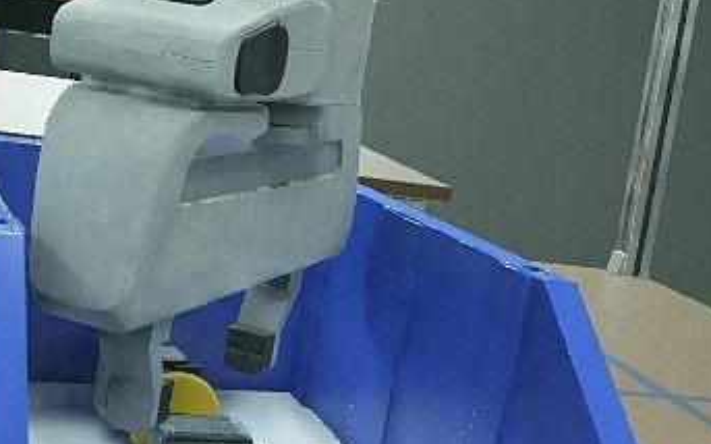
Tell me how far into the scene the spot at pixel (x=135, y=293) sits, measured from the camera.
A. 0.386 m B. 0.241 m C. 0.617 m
A
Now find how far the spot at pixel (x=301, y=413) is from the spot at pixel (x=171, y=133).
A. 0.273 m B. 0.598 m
A
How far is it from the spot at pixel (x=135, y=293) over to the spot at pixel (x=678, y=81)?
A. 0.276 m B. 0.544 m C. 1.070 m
C
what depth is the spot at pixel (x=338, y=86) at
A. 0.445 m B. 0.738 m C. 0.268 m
A
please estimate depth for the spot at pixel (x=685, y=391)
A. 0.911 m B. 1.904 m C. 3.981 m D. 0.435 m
A
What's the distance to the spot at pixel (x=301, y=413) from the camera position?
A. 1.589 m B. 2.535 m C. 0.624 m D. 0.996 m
C
